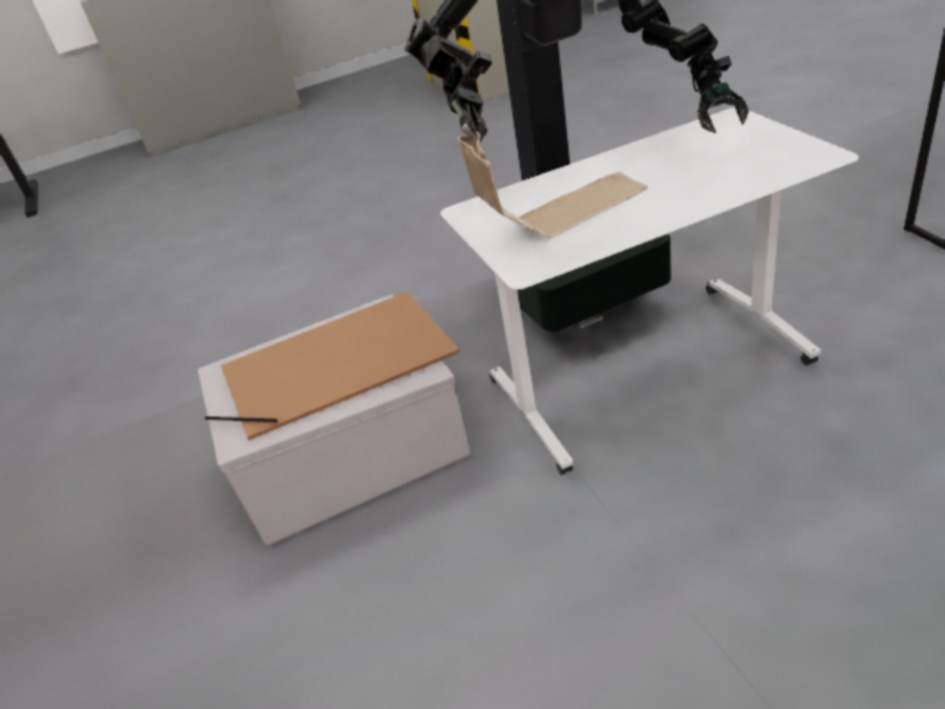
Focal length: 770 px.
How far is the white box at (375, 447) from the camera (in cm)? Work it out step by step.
Physical size ≈ 77.8 cm
Edge pixels: (231, 484), (463, 425)
Size in the image = sqrt((463 - 231)^2 + (484 - 425)^2) = 239 px
Distance from the camera = focal length * physical size / size in the image = 770 * 77.8 / 239 = 250.7 cm
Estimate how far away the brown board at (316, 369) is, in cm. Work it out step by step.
Physical size ≈ 72.8 cm
Edge pixels: (235, 402), (435, 322)
Size in the image = sqrt((435 - 235)^2 + (402 - 322)^2) = 215 px
Distance from the camera = focal length * physical size / size in the image = 770 * 72.8 / 215 = 260.7 cm
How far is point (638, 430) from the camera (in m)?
2.694
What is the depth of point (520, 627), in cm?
217.2
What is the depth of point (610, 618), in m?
2.147
